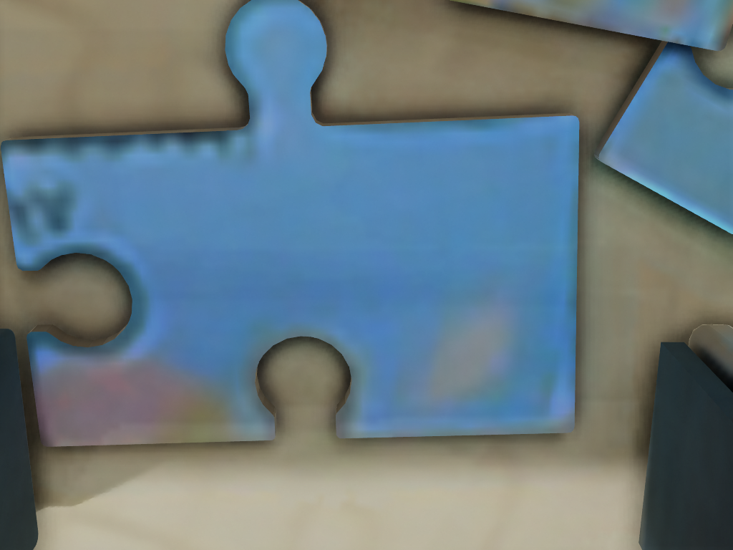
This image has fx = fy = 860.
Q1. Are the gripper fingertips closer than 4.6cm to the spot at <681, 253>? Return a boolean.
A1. True

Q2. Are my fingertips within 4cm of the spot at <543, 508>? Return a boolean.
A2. True

